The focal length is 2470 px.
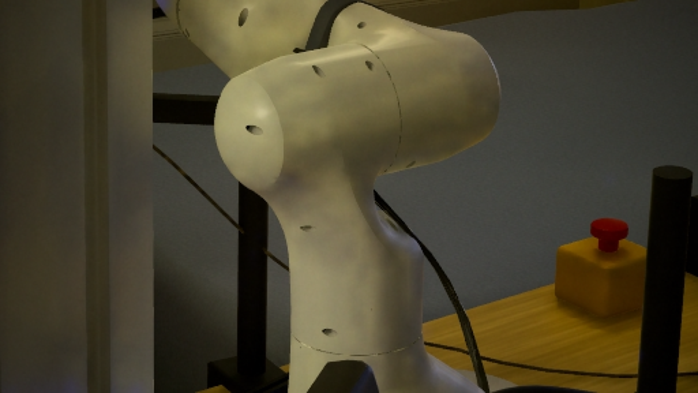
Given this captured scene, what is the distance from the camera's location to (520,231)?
3.411m

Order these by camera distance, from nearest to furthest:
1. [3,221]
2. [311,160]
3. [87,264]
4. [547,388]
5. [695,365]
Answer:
1. [3,221]
2. [87,264]
3. [311,160]
4. [547,388]
5. [695,365]

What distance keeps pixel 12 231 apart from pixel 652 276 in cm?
58.5

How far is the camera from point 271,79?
192.1cm

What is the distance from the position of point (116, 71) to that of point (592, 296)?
1160mm

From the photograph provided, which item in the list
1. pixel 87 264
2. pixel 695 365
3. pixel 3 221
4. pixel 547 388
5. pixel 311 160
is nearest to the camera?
pixel 3 221

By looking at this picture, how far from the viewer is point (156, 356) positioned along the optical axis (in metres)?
3.318

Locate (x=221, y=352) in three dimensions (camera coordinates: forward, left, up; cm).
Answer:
(313.0, 16.1, -19.7)

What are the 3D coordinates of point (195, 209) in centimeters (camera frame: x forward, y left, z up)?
(344.5, 21.4, -1.8)

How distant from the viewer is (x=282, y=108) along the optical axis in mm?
1907

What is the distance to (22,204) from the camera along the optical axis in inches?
54.16

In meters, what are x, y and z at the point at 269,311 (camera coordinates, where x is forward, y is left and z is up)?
(3.112, 0.100, -0.145)

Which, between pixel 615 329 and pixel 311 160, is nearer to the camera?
pixel 311 160

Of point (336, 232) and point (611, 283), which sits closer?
point (336, 232)

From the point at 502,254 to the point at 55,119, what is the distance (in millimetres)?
1939

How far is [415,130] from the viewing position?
1.972m

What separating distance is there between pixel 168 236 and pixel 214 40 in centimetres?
131.5

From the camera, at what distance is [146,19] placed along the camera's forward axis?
159.0 centimetres

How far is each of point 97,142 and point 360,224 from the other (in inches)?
18.81

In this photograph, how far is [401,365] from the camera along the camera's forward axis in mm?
2037

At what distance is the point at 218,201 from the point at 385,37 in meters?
1.499

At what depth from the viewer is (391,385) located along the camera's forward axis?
2.037 meters

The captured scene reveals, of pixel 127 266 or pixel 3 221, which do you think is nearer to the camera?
pixel 3 221
